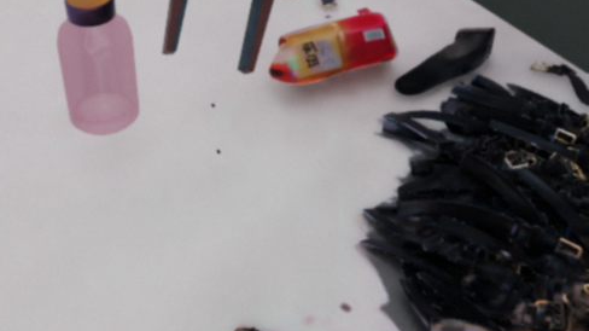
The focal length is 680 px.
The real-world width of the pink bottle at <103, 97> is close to 9.4 cm.
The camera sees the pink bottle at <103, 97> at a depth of 86.6 cm.
